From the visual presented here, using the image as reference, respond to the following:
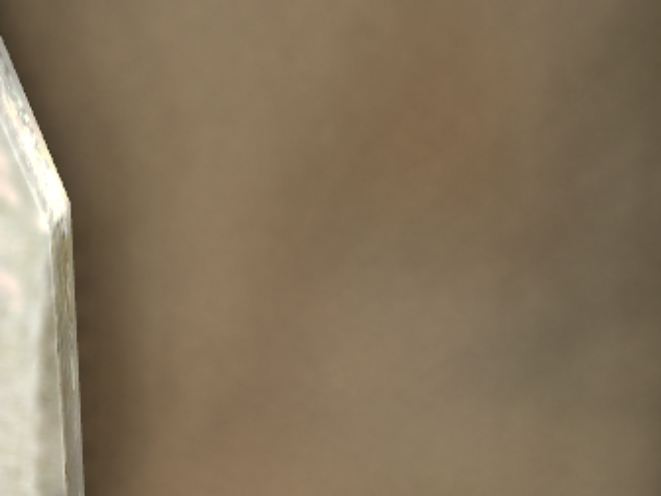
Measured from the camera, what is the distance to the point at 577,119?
136mm

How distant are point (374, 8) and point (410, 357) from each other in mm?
65

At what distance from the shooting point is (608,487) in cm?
16.9

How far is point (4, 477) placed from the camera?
143 mm

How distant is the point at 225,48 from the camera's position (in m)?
0.128

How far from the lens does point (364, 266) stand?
14.5 centimetres

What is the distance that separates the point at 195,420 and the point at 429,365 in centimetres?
4.8

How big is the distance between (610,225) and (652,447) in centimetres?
5.4

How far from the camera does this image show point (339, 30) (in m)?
0.128

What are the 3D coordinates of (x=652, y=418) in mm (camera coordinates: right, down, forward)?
(67, 35, 162)

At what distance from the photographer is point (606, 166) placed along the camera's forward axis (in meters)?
0.139

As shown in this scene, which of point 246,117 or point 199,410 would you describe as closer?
point 246,117

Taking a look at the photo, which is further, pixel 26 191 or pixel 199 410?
pixel 199 410

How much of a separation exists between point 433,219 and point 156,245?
5.0 centimetres

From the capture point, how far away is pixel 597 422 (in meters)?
0.162

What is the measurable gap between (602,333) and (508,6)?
2.58 inches

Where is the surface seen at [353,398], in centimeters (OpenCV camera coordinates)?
(0.5, 3.0, 15.6)

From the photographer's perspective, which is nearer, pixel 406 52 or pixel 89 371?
pixel 406 52

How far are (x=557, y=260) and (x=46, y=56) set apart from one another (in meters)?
0.095

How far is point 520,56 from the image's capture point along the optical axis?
0.131 metres

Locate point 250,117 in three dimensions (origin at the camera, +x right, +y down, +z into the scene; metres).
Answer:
(-0.013, -0.022, 0.132)
